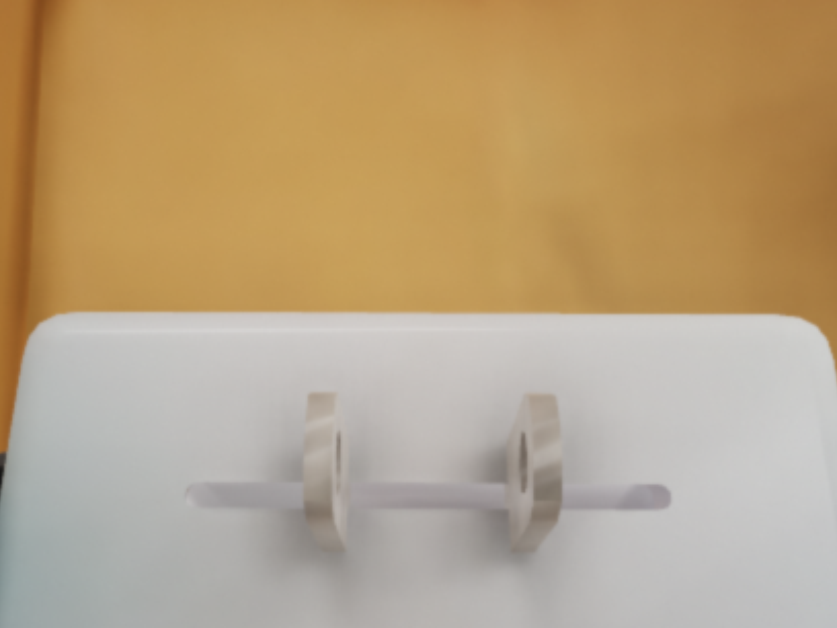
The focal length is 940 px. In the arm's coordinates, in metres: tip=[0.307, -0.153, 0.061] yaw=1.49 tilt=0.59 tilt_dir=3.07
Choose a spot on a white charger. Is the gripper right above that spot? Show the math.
White charger: pixel (606, 489)
Spot straight below the gripper: (445, 519)
Gap right in the picture ≈ 0.017 m
Gap up in the picture ≈ 0.003 m
Picture right, in the arm's axes = (cos(yaw), sin(yaw)) = (cos(1.49), sin(1.49)) = (0.081, 0.997)
Picture up, in the arm's axes = (-sin(yaw), cos(yaw)) = (-0.997, 0.081)
Move = gap right · picture right + gap up · picture up = 0.017 · (0.081, 0.997) + 0.003 · (-0.997, 0.081) = (-0.002, 0.017) m
Target = tip + move = (0.307, -0.153) + (-0.002, 0.017) = (0.305, -0.136) m
Distance to move = √((-0.002)² + 0.017²) = 0.017 m
Lined up (within 0.02 m)? 0.017 < 0.02, so yes
